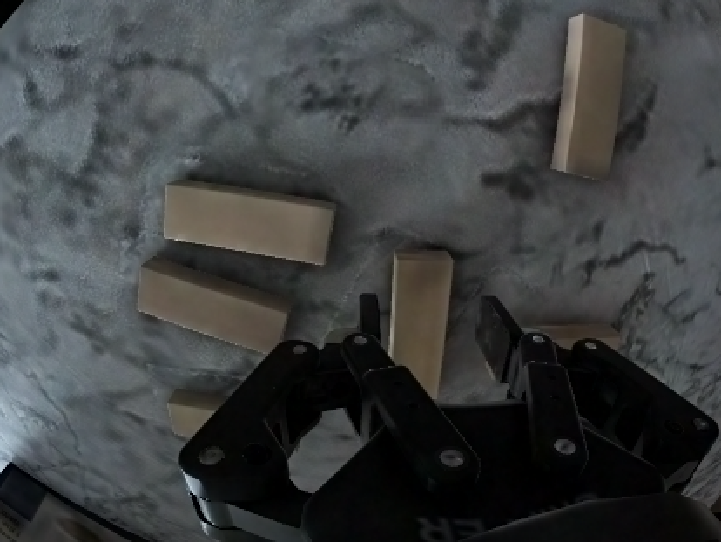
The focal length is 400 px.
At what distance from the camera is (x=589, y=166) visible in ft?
0.511

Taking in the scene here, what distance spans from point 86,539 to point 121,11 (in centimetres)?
39.1

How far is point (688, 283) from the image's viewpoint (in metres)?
0.193

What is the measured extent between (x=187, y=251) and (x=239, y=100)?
76mm

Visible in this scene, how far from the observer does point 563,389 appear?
0.090 metres

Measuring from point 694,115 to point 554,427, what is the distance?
20.4 centimetres

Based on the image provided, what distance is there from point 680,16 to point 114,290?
34.6 cm

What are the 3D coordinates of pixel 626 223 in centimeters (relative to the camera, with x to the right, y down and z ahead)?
(14.1, -2.6, 18.0)

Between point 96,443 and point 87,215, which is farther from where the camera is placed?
point 96,443

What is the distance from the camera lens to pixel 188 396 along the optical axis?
206 millimetres

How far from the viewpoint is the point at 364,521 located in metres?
0.063

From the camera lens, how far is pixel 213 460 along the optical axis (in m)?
0.071

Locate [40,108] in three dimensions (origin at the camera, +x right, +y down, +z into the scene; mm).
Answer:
(-172, -87, 156)

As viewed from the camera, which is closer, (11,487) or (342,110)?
(342,110)

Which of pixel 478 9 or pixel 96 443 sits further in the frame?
pixel 96 443

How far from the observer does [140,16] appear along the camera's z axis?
14.4 cm

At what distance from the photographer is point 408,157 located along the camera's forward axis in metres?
0.171
